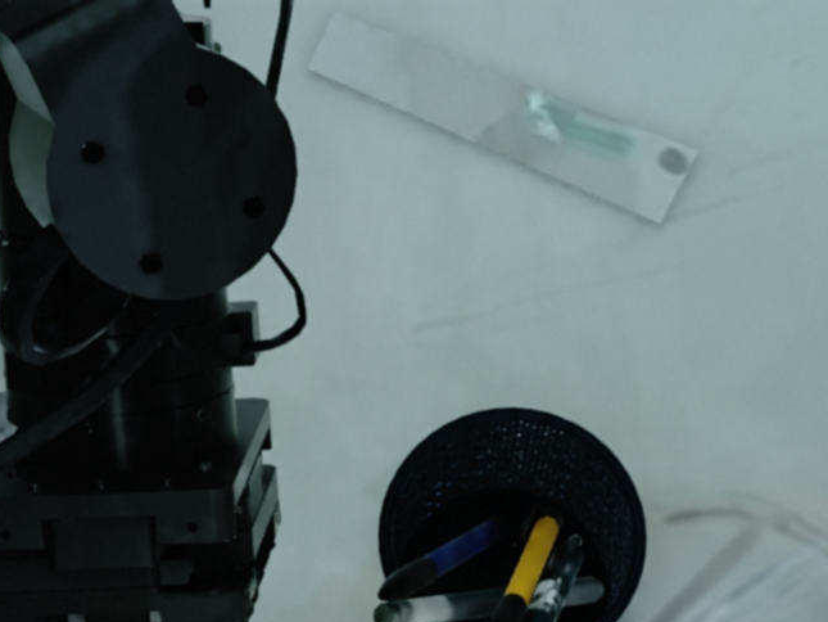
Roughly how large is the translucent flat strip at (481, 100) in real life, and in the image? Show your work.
Physical size ≈ 14.2 cm
Endpoints: (324, 31), (678, 187)
Size in the image = √((678 - 324)² + (187 - 31)²) = 387 px
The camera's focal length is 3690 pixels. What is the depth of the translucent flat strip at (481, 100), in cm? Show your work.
Distance from the camera = focal length · physical size / size in the image = 3690 · 14.2 / 387 = 135.4 cm
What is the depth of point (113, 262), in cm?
81.6
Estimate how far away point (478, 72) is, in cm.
135.2
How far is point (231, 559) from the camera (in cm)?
90.4
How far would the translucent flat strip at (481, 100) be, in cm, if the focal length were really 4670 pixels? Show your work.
Distance from the camera = focal length · physical size / size in the image = 4670 · 14.2 / 387 = 171.4 cm
